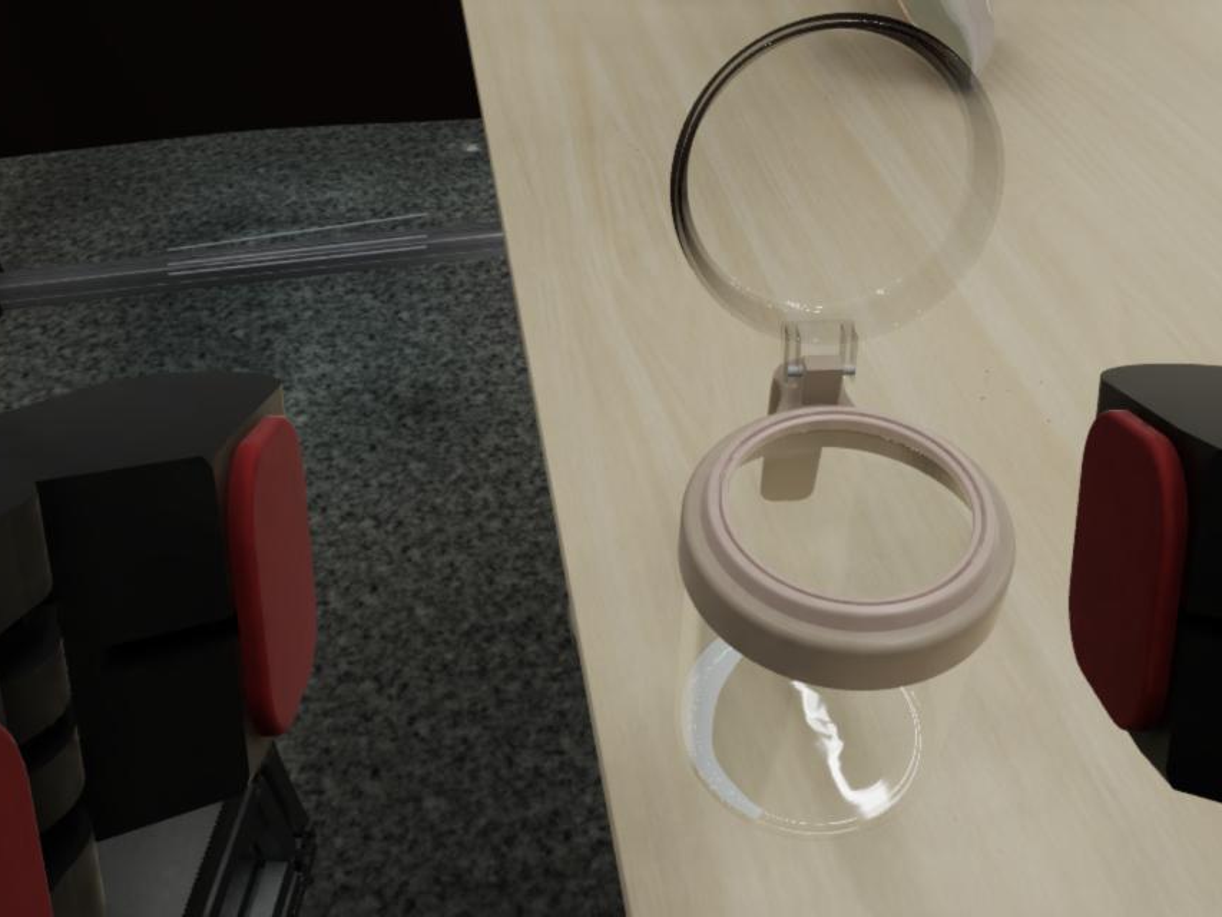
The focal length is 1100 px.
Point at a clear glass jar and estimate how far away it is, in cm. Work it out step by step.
Location: (860, 204)
Endpoints: (840, 13), (847, 839)
Span in the image = sqrt((847 - 840)^2 + (839 - 13)^2) = 826 px
Physical span: about 20.4 cm
Distance from the camera = focal length * physical span / span in the image = 1100 * 20.4 / 826 = 27.2 cm
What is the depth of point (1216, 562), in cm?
11.0
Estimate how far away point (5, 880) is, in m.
0.065
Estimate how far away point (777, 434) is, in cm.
27.5
